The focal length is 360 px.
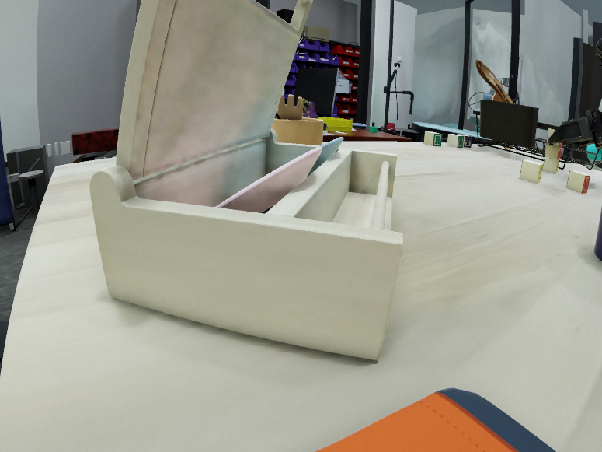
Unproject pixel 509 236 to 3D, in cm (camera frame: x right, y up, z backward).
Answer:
(15.4, -0.6, -23.2)

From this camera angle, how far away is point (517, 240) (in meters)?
0.225

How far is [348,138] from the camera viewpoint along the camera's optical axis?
5.846 feet

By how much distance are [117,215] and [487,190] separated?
0.381m

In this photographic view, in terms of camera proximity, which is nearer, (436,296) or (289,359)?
(289,359)

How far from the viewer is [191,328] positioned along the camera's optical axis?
0.397ft

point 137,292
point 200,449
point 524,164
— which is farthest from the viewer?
point 524,164

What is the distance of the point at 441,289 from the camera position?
0.158 metres

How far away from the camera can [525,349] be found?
4.48 inches

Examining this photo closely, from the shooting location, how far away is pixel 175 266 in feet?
0.384

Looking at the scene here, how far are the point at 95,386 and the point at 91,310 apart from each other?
0.045 metres

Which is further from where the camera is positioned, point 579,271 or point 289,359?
point 579,271

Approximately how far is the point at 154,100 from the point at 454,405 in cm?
12.9

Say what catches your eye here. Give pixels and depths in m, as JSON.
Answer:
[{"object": "whitish wooden box", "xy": [315, 289], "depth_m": 0.106}, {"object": "black utensil holder", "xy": [500, 115], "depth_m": 0.731}]

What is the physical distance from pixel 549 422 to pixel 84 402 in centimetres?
14.0

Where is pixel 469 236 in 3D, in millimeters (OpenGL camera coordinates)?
(116, -6, -227)

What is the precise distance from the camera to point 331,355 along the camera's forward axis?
113 millimetres

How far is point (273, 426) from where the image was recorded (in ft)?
0.274
